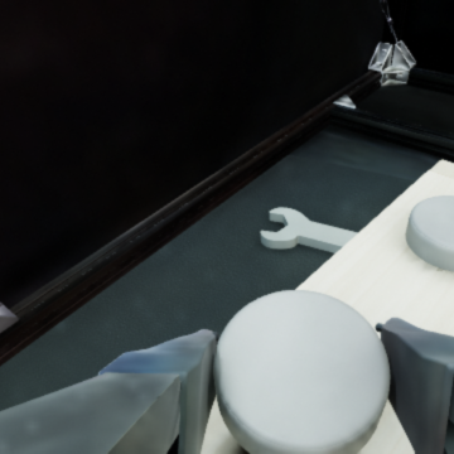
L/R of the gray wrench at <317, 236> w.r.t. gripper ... right
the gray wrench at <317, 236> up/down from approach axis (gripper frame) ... down by 2.7 inches
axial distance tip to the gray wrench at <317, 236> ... 9.8 inches
